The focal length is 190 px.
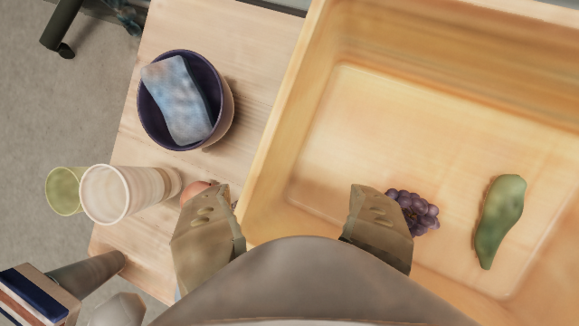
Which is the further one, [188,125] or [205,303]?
[188,125]

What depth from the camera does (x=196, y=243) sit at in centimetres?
6.4

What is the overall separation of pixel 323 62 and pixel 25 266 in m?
0.555

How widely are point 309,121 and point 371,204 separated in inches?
8.68

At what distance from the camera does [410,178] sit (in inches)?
11.29

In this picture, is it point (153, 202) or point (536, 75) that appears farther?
point (153, 202)

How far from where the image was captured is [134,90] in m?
0.382

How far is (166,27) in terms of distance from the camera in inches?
14.13

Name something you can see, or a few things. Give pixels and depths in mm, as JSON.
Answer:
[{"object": "blue sponge", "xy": [183, 118], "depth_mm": 284}, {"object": "white round container", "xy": [145, 190], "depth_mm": 286}]

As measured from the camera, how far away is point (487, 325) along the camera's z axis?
0.706 ft

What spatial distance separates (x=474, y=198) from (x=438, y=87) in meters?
0.166

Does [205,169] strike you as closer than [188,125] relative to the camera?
No

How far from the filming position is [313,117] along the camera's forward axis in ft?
1.001

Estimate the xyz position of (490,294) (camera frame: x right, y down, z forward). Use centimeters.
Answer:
(28.8, 18.8, 27.3)

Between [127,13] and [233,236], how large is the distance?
3.822 ft

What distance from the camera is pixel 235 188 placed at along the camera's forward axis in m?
0.349

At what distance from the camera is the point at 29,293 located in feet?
0.909

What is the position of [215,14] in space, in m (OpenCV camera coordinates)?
(-0.131, -0.264, 0.338)
